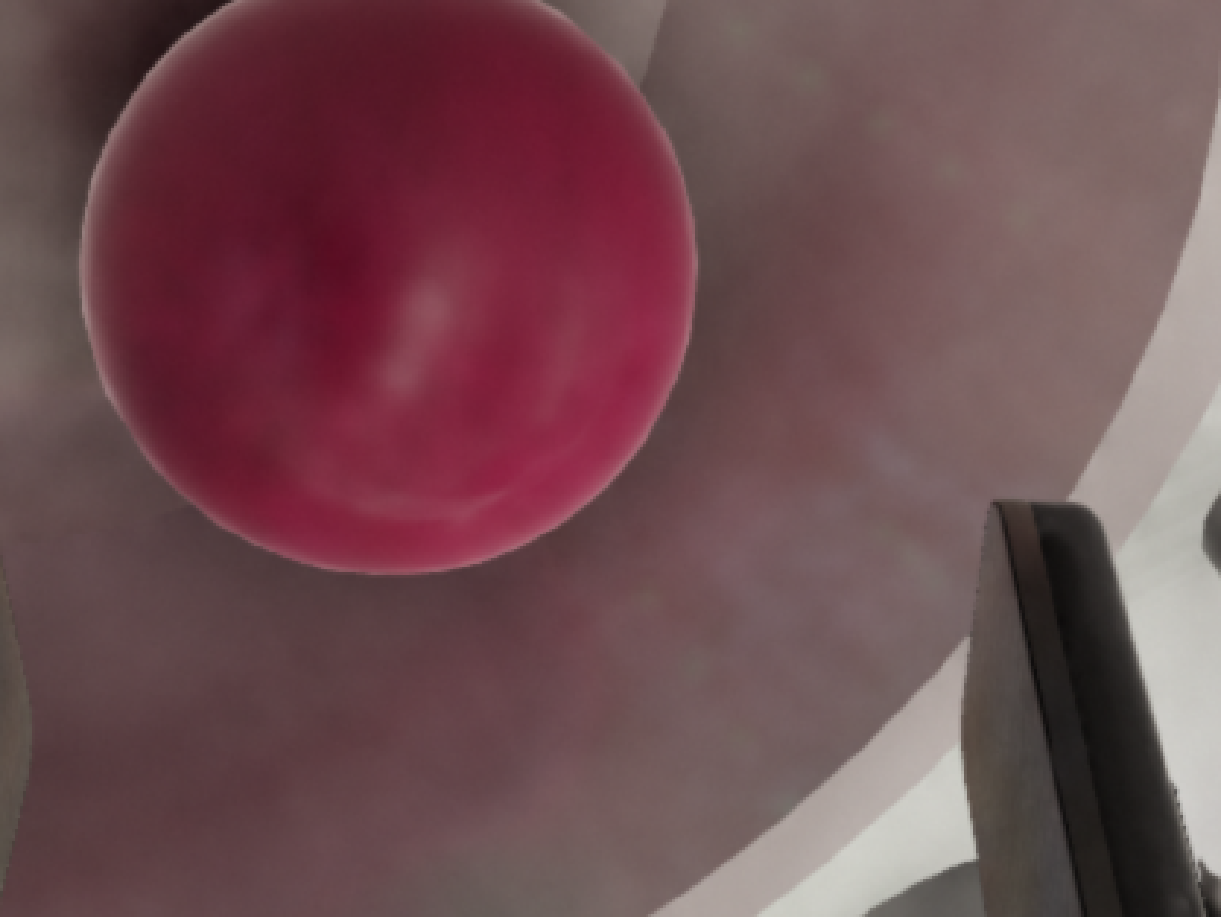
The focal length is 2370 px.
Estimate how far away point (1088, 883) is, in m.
0.114
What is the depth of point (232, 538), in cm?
23.1
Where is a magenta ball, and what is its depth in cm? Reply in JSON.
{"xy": [328, 156], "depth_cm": 17.0}
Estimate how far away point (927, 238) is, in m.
0.205
